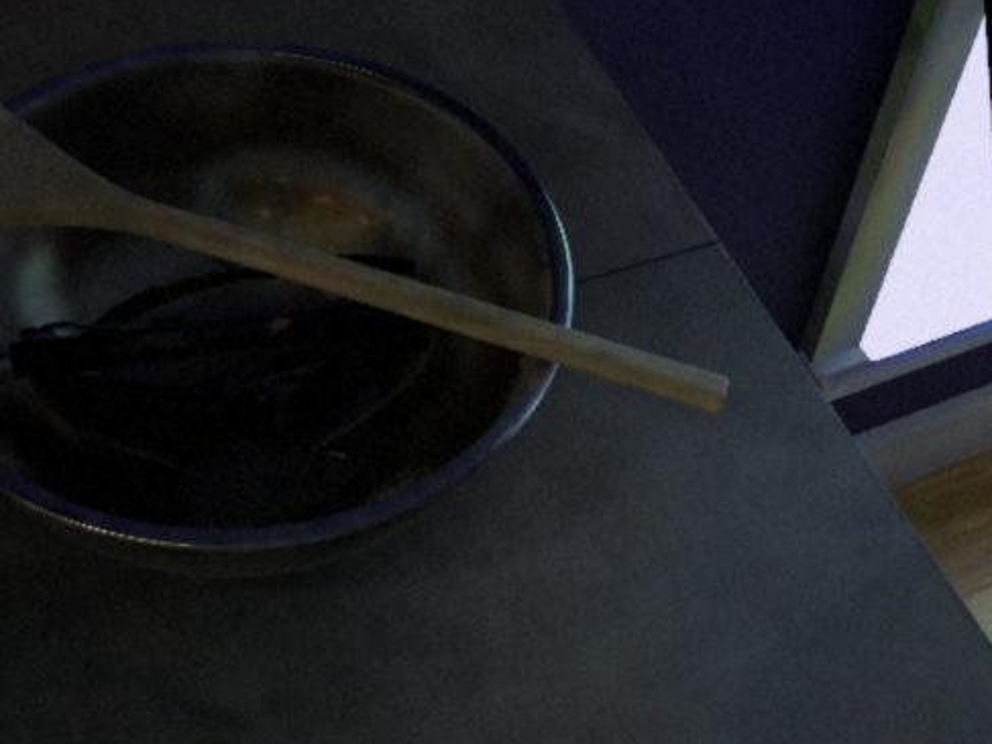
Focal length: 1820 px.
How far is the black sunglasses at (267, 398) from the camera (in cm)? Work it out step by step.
Real size ≈ 10.6 cm
Endpoints: (73, 430), (417, 374)
Size in pixels = √((417 - 73)² + (430 - 374)²) = 349 px
Distance from the camera = focal length × real size / size in pixels = 1820 × 10.6 / 349 = 55.3 cm
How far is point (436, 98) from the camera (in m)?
0.591
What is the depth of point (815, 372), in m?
1.310
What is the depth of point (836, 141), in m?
1.144
